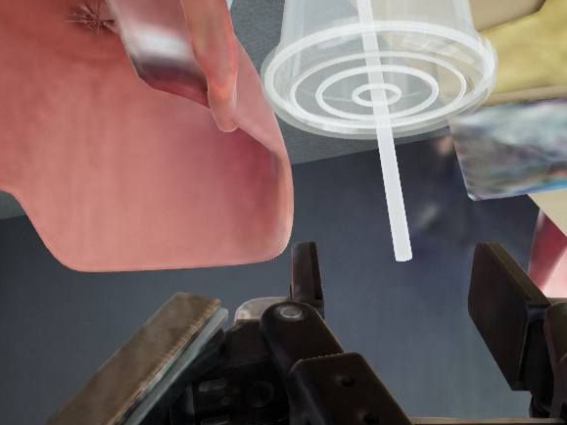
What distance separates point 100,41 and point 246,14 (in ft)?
2.176

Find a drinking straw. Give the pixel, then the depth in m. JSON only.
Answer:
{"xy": [399, 243], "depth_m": 0.223}

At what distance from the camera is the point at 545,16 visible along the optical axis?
0.404 metres

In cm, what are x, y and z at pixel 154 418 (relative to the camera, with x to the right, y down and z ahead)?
(-2.0, 3.2, 9.6)

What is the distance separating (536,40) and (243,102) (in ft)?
1.598

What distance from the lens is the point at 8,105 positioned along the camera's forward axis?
113.1cm

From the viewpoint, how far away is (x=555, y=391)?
105mm

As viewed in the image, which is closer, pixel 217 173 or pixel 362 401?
pixel 362 401

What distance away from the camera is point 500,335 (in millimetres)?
144

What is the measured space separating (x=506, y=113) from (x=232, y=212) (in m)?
0.630

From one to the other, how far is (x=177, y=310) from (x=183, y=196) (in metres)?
1.058

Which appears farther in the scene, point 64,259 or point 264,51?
point 264,51

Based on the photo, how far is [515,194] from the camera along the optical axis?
0.798 m

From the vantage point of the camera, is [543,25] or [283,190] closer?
[543,25]

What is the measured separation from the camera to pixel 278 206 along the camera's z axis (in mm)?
1007

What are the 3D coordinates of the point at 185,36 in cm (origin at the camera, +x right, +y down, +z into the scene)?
(-12.6, -22.5, 79.2)

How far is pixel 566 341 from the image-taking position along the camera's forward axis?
111 mm

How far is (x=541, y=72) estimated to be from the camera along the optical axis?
47.7 cm
